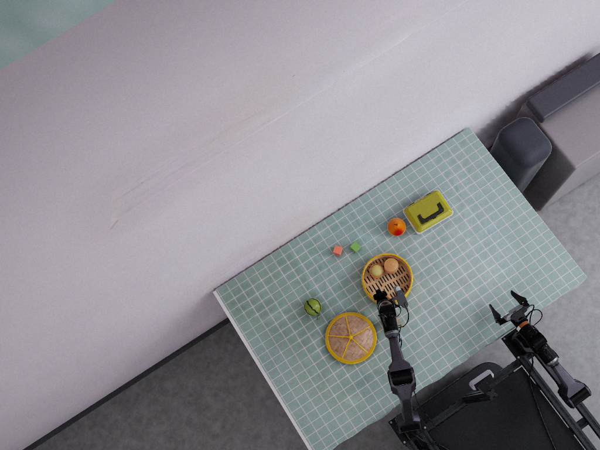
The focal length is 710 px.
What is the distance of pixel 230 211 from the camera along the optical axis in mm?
2443

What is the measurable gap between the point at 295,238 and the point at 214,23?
5.842 feet

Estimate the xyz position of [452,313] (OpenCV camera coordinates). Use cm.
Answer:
(65.3, 38.0, 302.3)

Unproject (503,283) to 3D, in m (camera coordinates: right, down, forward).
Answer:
(0.873, 0.253, 3.038)

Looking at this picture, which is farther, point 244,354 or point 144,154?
point 244,354

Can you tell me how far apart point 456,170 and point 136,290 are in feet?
4.980

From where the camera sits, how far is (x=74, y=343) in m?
2.701

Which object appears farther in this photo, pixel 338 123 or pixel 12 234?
pixel 338 123

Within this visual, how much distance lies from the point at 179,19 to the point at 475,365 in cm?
281.1

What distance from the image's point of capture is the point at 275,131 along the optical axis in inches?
82.25

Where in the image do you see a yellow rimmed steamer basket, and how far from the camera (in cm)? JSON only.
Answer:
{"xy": [364, 283], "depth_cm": 306.9}

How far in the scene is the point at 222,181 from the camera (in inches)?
86.03

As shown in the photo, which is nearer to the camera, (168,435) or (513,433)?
(513,433)

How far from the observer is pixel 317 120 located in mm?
2198

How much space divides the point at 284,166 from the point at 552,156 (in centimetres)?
157.1

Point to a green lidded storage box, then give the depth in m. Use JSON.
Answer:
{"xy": [432, 209], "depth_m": 3.066}

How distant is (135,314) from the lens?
282.9 centimetres

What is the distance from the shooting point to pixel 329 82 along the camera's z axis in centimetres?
201.6

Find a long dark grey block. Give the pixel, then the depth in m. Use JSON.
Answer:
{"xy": [560, 90], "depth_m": 3.242}

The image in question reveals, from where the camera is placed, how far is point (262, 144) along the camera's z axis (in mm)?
2115
